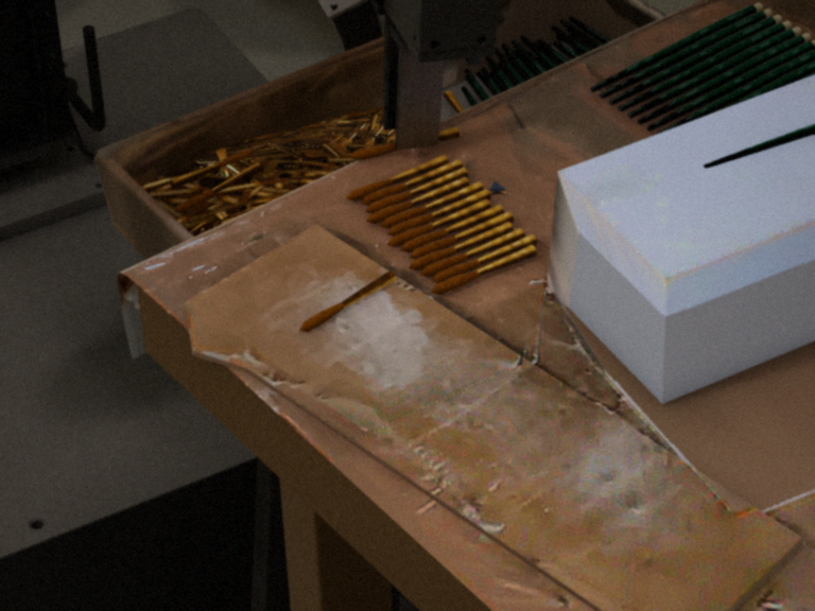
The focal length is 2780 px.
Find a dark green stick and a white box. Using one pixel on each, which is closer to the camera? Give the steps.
Dark green stick: at (656, 125), depth ≈ 162.7 cm
White box: at (653, 256), depth ≈ 140.4 cm
Depths: 140.4 < 162.7
Closer to the camera: white box
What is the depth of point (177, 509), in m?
2.052
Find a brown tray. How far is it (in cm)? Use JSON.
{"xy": [298, 108], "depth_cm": 193.1}
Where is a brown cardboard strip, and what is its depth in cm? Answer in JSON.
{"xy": [519, 453], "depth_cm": 141.3}
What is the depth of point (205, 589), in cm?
211.5
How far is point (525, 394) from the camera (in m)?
1.447
